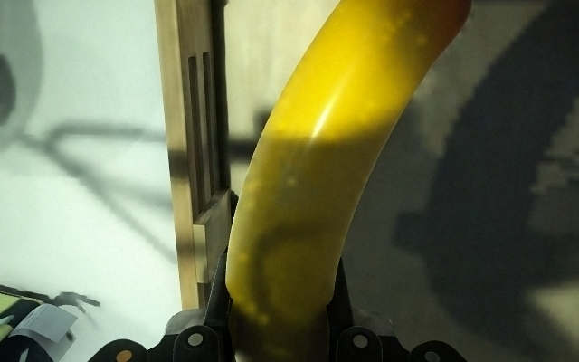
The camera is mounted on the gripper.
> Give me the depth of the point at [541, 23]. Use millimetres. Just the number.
198
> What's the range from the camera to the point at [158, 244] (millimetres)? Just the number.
267
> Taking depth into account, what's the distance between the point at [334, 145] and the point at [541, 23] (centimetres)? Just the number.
14.0
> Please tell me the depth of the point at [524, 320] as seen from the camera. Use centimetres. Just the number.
25.1
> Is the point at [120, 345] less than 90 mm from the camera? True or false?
False.
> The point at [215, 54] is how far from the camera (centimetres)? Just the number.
21.9
